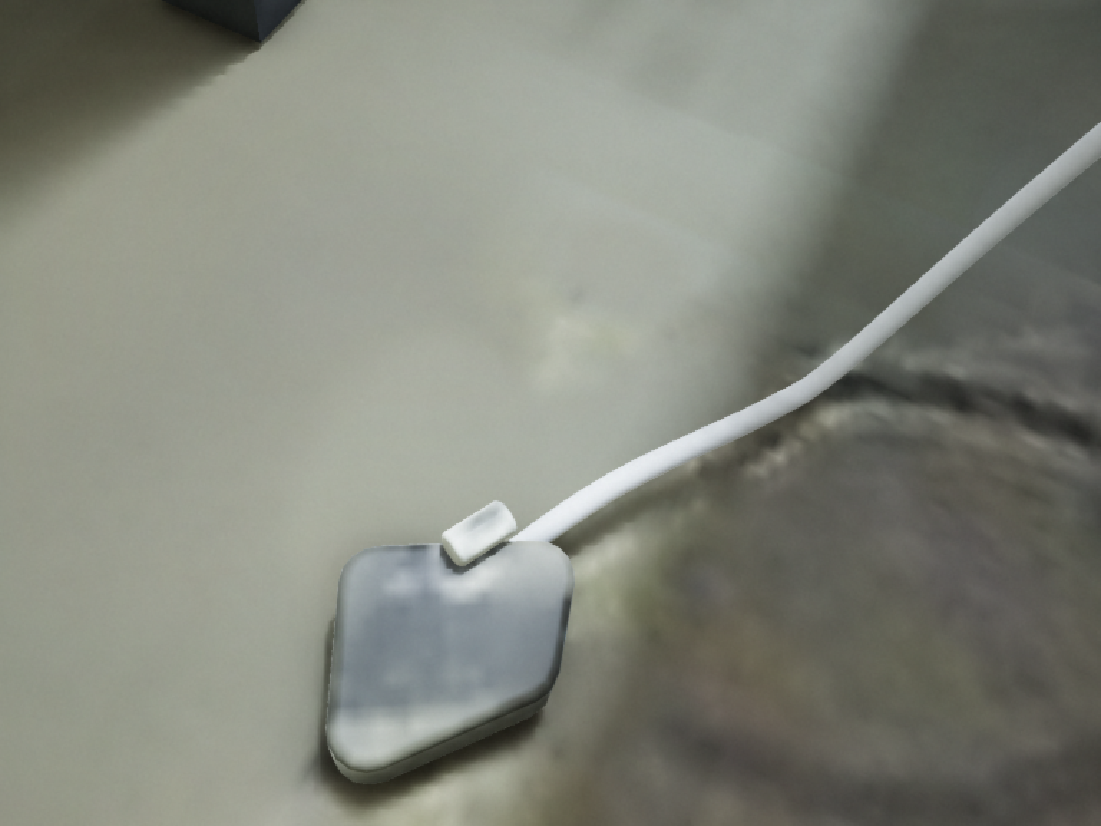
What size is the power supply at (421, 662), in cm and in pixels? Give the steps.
True span ~ 6.7 cm
Edges: (331, 662), (561, 662)
Apparent span = 561 - 331 = 230 px
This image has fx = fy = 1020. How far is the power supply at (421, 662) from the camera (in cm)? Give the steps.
Distance = focal length * true span / apparent span = 1020 * 6.7 / 230 = 29.7 cm
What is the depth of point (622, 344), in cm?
39.2
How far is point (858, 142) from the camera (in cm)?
46.2
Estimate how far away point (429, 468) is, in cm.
35.7
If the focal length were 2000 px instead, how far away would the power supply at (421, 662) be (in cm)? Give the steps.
Distance = focal length * true span / apparent span = 2000 * 6.7 / 230 = 58.3 cm
